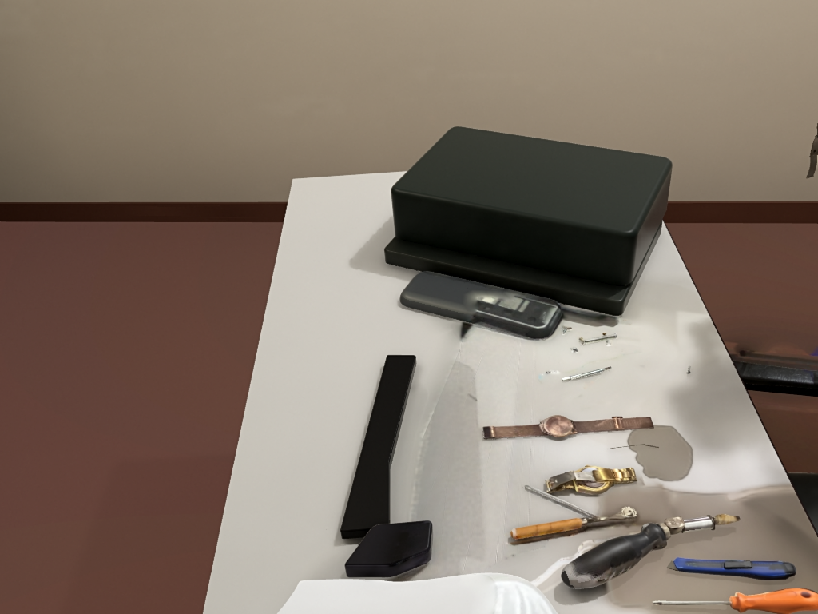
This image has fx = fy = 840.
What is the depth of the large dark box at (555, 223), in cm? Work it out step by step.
Real size: about 44.5 cm
Edge pixels: (391, 199), (658, 239)
Apparent size = sqrt((658 - 391)^2 + (239 - 199)^2) = 270 px
Depth = focal length * real size / apparent size = 840 * 44.5 / 270 = 138.4 cm
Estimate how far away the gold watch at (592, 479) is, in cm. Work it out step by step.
Real size: about 10.5 cm
Edge pixels: (548, 478), (634, 481)
Apparent size = sqrt((634 - 548)^2 + (481 - 478)^2) = 86 px
Depth = focal length * real size / apparent size = 840 * 10.5 / 86 = 102.6 cm
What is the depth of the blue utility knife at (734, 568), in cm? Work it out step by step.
Real size: about 13.7 cm
Edge pixels: (667, 566), (796, 571)
Apparent size = sqrt((796 - 667)^2 + (571 - 566)^2) = 129 px
Depth = focal length * real size / apparent size = 840 * 13.7 / 129 = 89.2 cm
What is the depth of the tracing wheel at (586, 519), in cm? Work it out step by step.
Real size: about 15.4 cm
Edge pixels: (510, 533), (636, 511)
Apparent size = sqrt((636 - 510)^2 + (533 - 511)^2) = 128 px
Depth = focal length * real size / apparent size = 840 * 15.4 / 128 = 101.1 cm
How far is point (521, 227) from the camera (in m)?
1.326
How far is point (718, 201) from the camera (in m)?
2.848
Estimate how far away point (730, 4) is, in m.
2.459
